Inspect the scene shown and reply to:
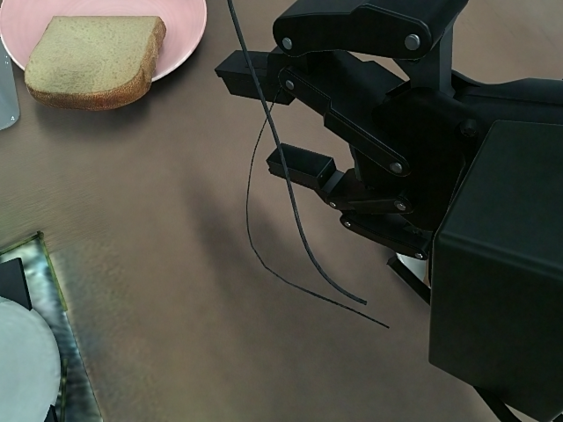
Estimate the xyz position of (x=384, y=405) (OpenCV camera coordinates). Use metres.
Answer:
(0.085, 0.160, 0.260)

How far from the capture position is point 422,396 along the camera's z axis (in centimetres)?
26.4

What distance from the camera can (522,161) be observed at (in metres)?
0.08

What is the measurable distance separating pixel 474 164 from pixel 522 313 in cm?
3.7

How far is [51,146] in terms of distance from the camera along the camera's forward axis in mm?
305

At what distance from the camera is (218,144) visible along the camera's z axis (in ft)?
1.05

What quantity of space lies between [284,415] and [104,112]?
0.33 m

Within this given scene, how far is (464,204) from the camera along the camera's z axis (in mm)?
75

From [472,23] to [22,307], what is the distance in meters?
0.58

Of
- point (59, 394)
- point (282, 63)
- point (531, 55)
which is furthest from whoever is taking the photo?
point (531, 55)

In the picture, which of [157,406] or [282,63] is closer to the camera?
[282,63]

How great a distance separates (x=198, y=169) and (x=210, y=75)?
114mm

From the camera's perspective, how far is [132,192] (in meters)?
0.30

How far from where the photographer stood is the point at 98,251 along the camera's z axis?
0.28 metres

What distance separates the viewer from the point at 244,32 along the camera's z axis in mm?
369

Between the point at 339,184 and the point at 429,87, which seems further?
the point at 339,184

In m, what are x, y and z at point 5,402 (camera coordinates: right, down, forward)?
(-0.177, 0.123, 0.202)

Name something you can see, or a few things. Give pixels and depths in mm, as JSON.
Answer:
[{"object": "bread slice", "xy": [96, 53], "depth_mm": 297}]
